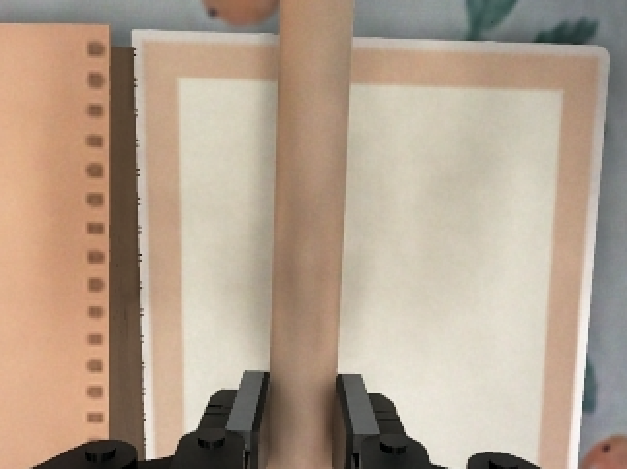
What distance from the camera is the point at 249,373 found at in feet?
0.488

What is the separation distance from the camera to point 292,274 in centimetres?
14.0

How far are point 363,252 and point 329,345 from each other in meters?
0.049

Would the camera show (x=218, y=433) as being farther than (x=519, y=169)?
No

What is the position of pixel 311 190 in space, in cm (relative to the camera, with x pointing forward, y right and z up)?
(13.7, 0.0, 1.0)

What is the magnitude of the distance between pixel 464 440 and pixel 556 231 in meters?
0.071

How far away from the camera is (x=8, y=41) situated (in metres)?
0.174

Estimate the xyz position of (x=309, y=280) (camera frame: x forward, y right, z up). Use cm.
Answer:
(13.9, -0.1, -1.0)

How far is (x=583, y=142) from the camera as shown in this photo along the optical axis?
184 mm

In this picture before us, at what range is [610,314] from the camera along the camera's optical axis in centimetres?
20.0

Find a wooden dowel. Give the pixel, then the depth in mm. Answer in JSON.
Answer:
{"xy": [323, 72], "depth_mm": 134}

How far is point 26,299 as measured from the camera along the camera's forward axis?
184 millimetres

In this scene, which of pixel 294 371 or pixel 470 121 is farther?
pixel 470 121

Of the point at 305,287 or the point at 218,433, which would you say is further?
the point at 305,287

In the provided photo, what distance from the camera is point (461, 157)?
0.184 meters

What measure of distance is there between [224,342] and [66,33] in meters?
0.100

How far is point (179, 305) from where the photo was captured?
18.8 centimetres

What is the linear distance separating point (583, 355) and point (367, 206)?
82mm
